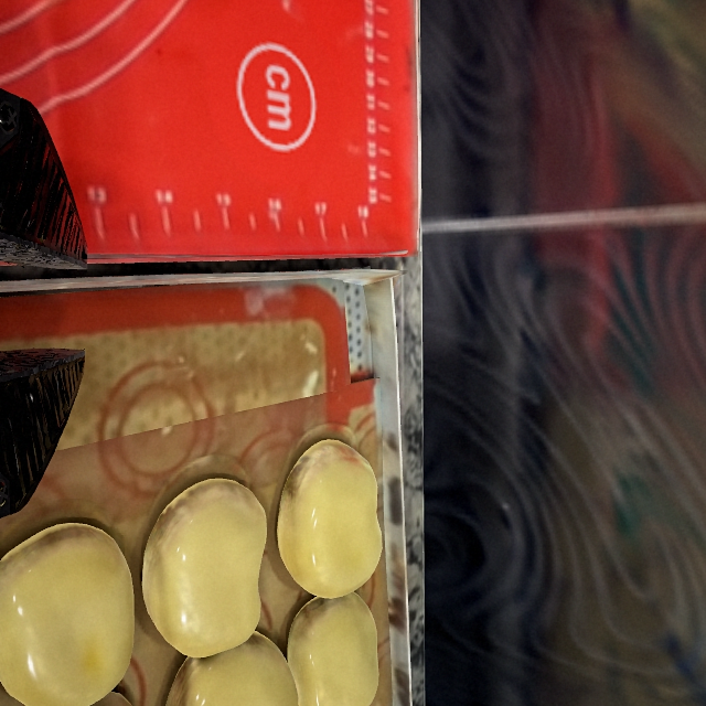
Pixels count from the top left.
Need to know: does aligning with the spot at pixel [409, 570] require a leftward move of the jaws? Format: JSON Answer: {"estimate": false}
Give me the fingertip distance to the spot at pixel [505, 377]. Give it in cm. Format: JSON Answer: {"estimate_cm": 25.3}
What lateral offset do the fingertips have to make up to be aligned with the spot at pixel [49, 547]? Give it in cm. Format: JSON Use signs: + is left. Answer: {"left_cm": 2.7}
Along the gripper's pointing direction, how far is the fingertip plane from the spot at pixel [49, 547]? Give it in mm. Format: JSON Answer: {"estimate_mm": 41}
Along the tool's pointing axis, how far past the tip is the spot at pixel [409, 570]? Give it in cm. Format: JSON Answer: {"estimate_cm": 20.7}
